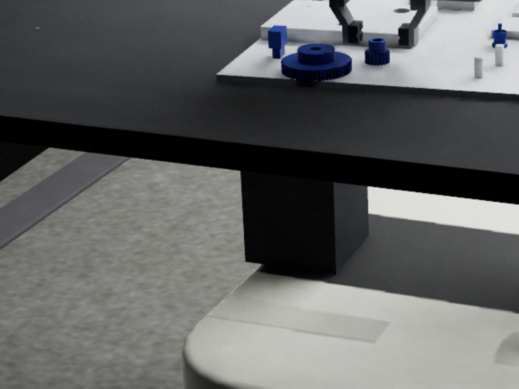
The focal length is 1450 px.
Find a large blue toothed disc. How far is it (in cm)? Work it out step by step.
Position in the image: (322, 58)
Edges: (281, 62), (351, 62)
Apparent size = 351 − 281 = 70 px
Physical size ≈ 6.3 cm
Depth = focal length × physical size ÷ apparent size = 1450 × 6.3 ÷ 70 = 130.5 cm
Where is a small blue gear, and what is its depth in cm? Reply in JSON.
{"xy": [372, 58], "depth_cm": 130.2}
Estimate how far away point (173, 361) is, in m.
2.43
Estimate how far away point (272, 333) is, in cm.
188.9
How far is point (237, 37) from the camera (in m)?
1.43
